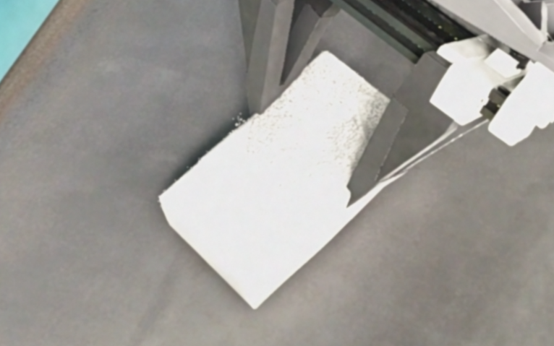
What is the Euclidean distance between pixel [352, 116] and the white sponge seen at [271, 162], in millimetres?
41 mm
Camera distance of the white sponge seen at [271, 162], in millimetres?
392 mm
What distance is pixel [531, 180] from the camera at, in millimetres?
418 mm
At what distance from the camera does pixel [399, 183] appear, in millimetres?
420 mm
